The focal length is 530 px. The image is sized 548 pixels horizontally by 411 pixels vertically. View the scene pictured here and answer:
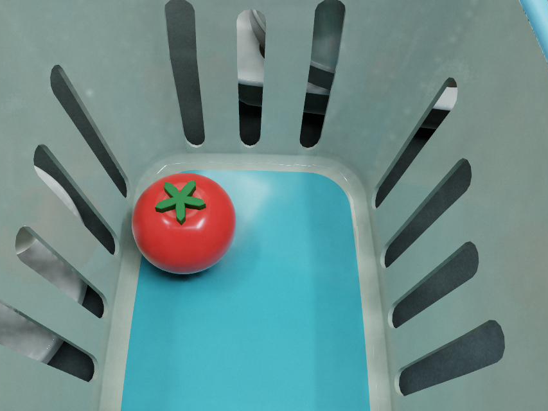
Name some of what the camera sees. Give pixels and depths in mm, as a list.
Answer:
- toy tomato [168, 216]: 220 mm

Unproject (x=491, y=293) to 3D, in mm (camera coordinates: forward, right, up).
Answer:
(165, 67, -27)

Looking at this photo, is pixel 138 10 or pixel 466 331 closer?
pixel 466 331

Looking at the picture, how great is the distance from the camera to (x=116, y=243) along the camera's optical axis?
0.802 ft

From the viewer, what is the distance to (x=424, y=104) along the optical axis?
0.219 meters

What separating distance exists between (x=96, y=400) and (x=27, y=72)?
0.128m

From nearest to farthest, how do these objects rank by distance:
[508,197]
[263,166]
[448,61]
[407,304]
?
[508,197] → [448,61] → [407,304] → [263,166]

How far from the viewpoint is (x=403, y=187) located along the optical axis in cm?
23.2

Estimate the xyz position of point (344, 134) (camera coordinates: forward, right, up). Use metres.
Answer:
(0.268, 0.035, 0.035)

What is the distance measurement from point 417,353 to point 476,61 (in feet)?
0.356

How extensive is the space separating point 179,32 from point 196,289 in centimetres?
17.6

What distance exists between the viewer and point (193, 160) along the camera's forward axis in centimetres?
27.9

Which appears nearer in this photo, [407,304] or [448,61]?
[448,61]

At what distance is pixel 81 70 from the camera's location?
0.214 meters

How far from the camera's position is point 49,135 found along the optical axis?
192 mm

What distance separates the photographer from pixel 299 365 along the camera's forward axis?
228mm

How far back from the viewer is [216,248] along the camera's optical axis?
0.738 ft

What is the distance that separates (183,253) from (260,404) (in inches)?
2.74
